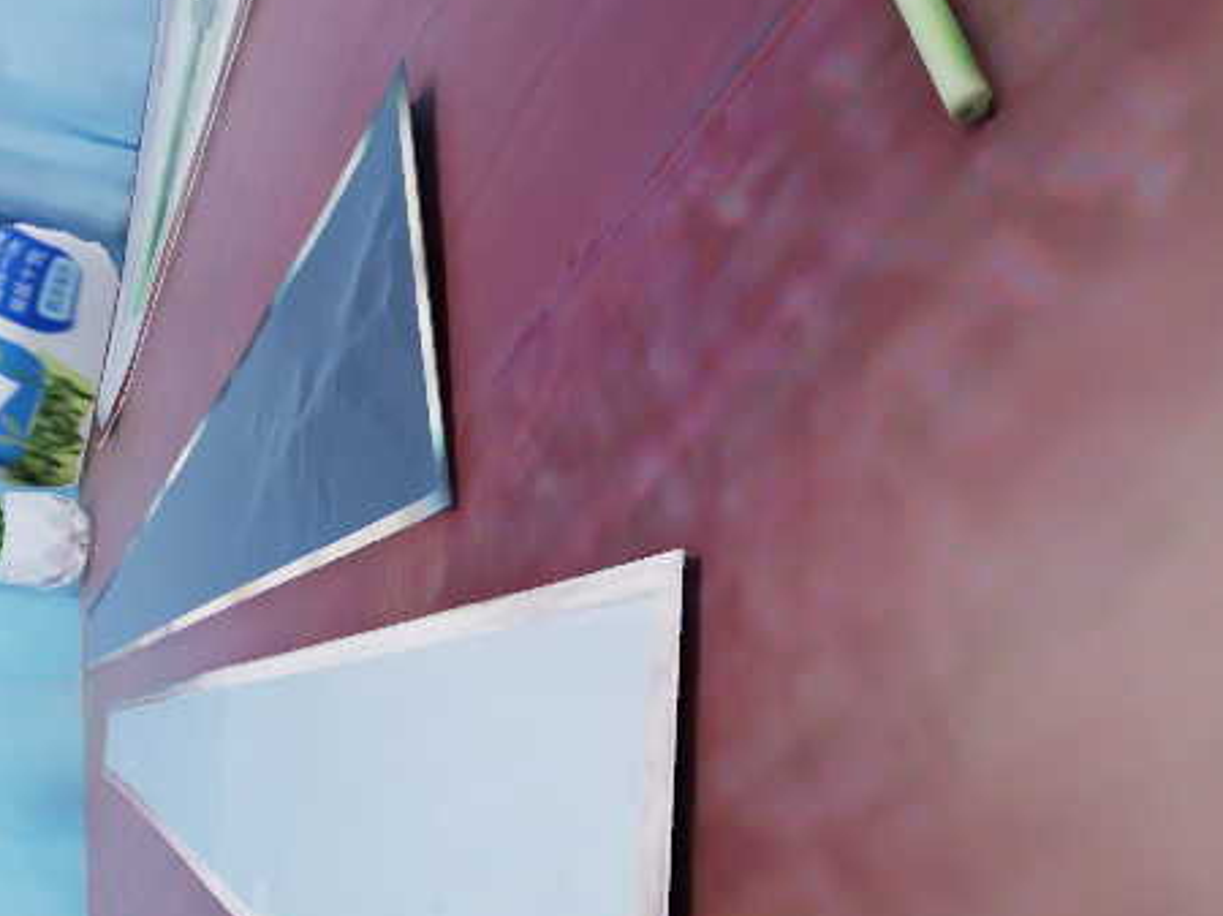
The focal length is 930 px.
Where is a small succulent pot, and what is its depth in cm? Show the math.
Location: (14, 528)
Endpoints: (10, 584), (23, 492)
Apparent size = sqrt((23 - 10)^2 + (584 - 492)^2) = 93 px
True size ≈ 5.7 cm
Depth = focal length * true size / apparent size = 930 * 5.7 / 93 = 57.0 cm
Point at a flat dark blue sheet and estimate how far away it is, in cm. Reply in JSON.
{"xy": [278, 449], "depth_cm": 29.6}
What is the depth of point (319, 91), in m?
0.30
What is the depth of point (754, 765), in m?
0.13
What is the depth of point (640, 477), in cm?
15.7
